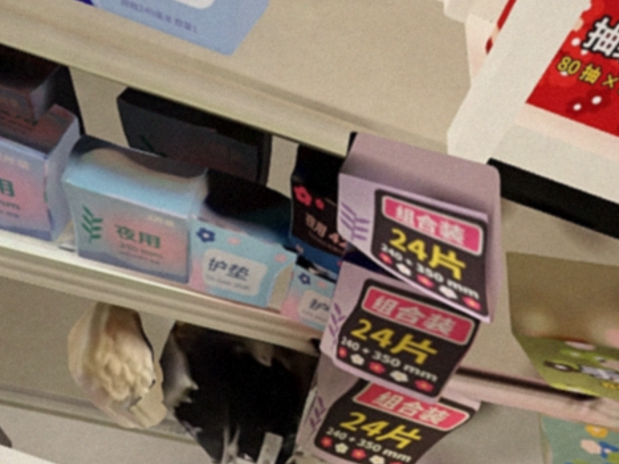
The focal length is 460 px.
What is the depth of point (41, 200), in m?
0.470
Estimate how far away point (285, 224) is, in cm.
50.7
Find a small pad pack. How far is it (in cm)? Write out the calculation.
Position in the image: (239, 222)
Edge pixels: (228, 298), (256, 183)
Size in the image = sqrt((256 - 228)^2 + (298 - 183)^2) = 118 px
Physical size: about 13.5 cm
Depth = focal length * physical size / size in the image = 460 * 13.5 / 118 = 52.6 cm
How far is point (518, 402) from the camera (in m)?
0.599
